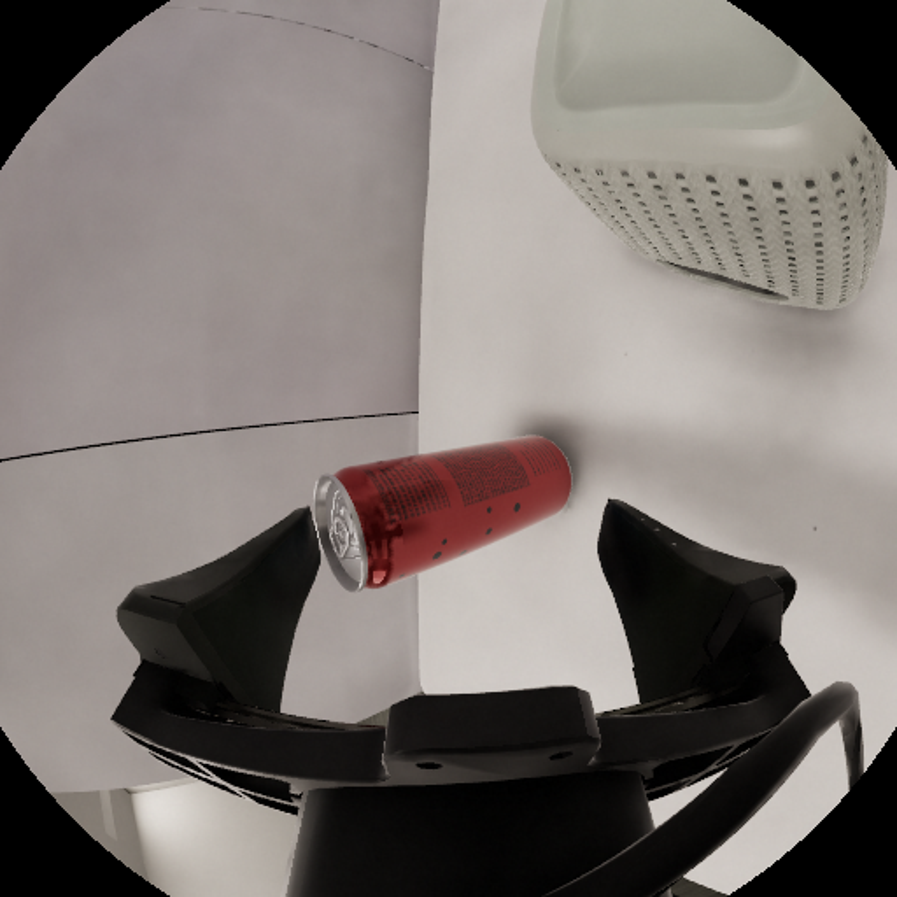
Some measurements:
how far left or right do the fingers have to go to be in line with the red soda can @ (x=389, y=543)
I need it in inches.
Left: 1.0 in

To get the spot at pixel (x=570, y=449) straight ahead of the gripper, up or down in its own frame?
Down

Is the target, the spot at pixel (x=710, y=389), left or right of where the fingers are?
Right

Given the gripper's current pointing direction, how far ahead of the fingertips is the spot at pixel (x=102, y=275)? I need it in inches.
3.0 in

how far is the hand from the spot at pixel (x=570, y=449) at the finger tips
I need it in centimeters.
12.7 cm

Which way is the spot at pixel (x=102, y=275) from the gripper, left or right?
Left

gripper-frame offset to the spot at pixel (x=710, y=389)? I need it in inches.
Right: 5.0 in, up: 1.7 in, forward: 1.8 in

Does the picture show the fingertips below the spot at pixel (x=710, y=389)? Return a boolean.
True

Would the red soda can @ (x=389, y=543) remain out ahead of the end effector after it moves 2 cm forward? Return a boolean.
False

